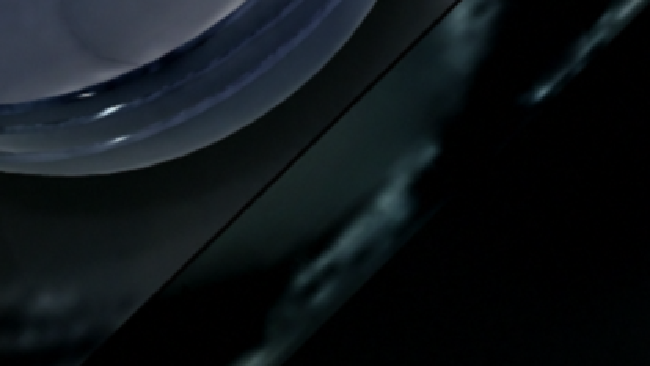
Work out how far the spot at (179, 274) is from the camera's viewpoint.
0.730 m
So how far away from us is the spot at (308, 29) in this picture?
0.666 m
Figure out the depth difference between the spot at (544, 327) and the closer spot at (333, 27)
0.105 m
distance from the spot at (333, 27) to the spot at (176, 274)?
0.095 m
